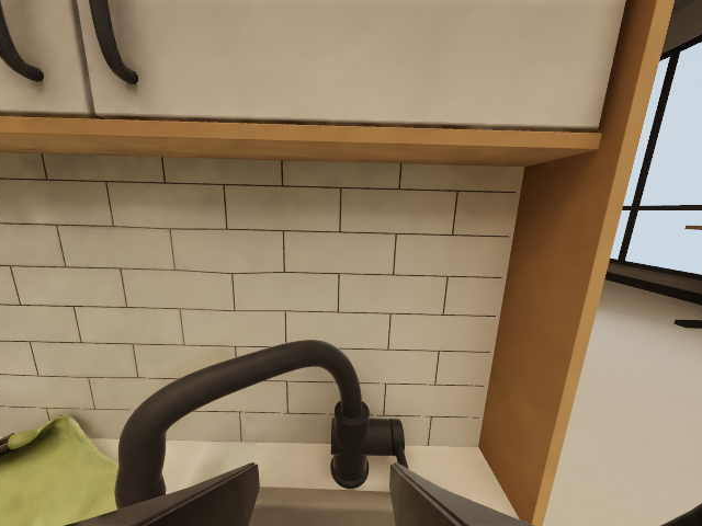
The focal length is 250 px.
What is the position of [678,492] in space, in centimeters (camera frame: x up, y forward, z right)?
(-66.4, 75.8, 94.2)

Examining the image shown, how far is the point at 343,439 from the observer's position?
218mm

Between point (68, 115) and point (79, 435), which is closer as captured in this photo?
point (68, 115)

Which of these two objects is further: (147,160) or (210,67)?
(147,160)

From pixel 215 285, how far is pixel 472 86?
0.796 ft

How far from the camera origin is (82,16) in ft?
0.43

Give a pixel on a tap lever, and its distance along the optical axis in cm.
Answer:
(399, 448), 21.9 cm

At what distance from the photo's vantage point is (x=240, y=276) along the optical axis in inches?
8.90

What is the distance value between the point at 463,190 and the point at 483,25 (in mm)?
105

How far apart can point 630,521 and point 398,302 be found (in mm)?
1031

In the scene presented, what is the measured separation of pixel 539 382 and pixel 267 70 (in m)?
0.28

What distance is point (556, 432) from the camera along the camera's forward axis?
0.590 feet

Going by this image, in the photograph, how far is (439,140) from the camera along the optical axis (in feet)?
0.49

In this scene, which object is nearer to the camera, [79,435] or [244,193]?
[244,193]

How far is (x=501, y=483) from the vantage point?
0.764ft

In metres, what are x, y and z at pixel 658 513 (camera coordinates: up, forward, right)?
(-0.671, 0.701, 0.821)

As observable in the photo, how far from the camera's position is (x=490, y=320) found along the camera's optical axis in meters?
0.24

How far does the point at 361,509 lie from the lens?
20.6 cm
